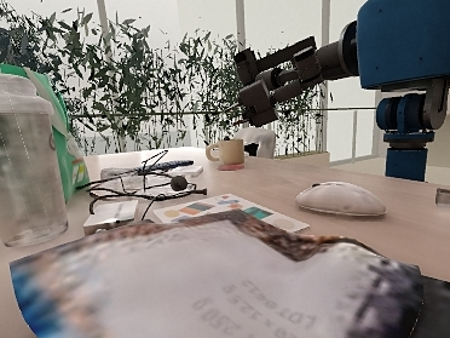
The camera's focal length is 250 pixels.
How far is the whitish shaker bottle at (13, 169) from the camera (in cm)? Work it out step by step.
True span: about 16.2 cm
Endpoints: (3, 112), (28, 245)
Span in pixels = sqrt((28 - 3)^2 + (245 - 112)^2) = 135 px
Depth = focal length * true span / span in pixels = 250 * 16.2 / 135 = 30.0 cm
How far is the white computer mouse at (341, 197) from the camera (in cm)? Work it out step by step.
True span: about 4.7 cm
Endpoints: (340, 214), (343, 183)
Span in pixels = sqrt((343 - 340)^2 + (214 - 183)^2) = 31 px
Depth = focal length * true span / span in pixels = 250 * 4.7 / 31 = 37.9 cm
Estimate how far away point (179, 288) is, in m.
0.163
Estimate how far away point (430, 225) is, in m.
0.312
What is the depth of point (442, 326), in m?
0.148
